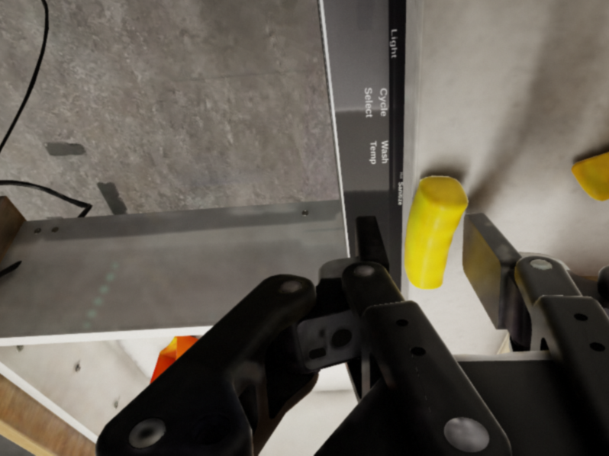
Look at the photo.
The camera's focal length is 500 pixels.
gripper lateral delta to the point at [173, 312]:
Left: 14.7 centimetres.
wrist cam up-down from the gripper's centerline to the point at [359, 156]:
Up: 0.9 centimetres.
alignment offset from the gripper's centerline to the point at [366, 108]:
Left: 1.3 centimetres, up: 3.5 centimetres.
tool tip to the point at [173, 312] along axis:
18.4 centimetres.
remaining stroke from the fingertips to the point at [359, 156]:
7.8 centimetres.
the point at [359, 156] horizontal side vs hand:
Left.
end effector to the point at [366, 108] axial:
6.3 centimetres.
